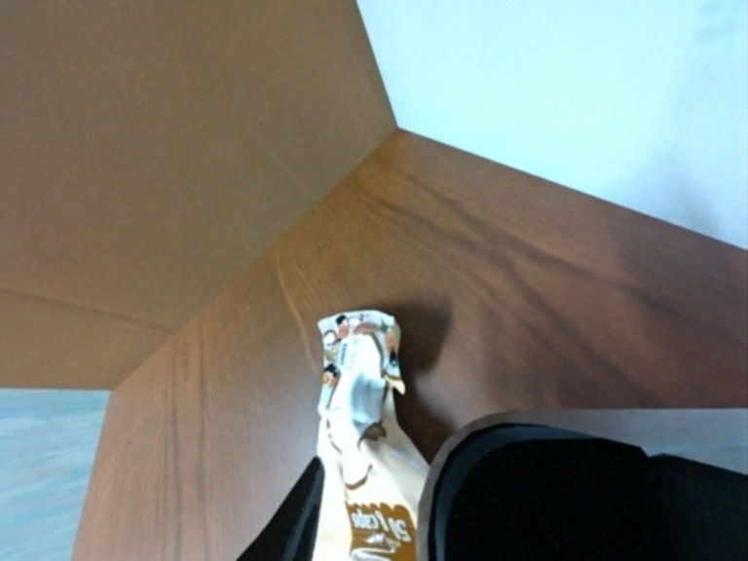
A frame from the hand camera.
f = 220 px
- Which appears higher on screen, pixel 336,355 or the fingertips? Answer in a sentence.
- Pixel 336,355 is higher in the photo.
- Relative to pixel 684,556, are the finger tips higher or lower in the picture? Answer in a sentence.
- In the picture, the finger tips appear higher than pixel 684,556.
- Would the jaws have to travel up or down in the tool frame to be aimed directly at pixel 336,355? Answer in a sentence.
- Move the gripper down.
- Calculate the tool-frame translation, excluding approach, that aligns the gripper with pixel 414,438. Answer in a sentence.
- Move 0.018 m right and 0.088 m down.
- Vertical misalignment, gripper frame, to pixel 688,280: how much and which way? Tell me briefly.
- Should be 0.058 m up.
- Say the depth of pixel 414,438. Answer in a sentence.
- That's 0.201 m.
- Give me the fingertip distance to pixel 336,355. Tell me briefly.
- Looks like 0.182 m.
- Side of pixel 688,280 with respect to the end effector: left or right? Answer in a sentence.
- That's right.
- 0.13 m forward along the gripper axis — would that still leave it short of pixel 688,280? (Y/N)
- N
